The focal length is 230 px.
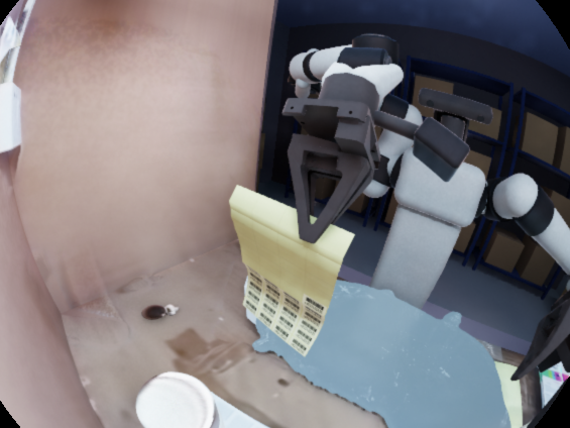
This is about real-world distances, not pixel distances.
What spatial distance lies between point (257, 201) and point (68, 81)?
0.379 metres

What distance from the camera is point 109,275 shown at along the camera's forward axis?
379 millimetres

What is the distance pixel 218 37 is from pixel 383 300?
28.27 inches

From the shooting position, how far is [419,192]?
42.7cm

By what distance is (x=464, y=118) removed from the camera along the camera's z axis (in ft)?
1.224

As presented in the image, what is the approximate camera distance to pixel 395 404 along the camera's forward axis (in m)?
0.247

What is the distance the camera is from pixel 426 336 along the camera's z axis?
1.242 feet

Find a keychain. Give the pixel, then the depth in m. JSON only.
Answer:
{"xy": [147, 311], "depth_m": 0.361}

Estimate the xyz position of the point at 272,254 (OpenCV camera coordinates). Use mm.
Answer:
(-13, 43, 240)

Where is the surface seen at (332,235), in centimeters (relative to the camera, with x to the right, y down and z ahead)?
(3.8, 1.7, 18.2)

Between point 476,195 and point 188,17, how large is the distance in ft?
2.260

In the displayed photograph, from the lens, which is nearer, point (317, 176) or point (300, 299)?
point (317, 176)

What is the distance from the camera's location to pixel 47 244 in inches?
9.97

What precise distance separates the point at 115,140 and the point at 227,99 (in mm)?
279

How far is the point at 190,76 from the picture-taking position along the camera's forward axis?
0.393 m

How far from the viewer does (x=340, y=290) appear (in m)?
0.511

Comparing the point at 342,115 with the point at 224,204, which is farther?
the point at 224,204

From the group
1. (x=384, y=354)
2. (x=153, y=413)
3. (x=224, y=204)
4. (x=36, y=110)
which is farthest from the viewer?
(x=224, y=204)
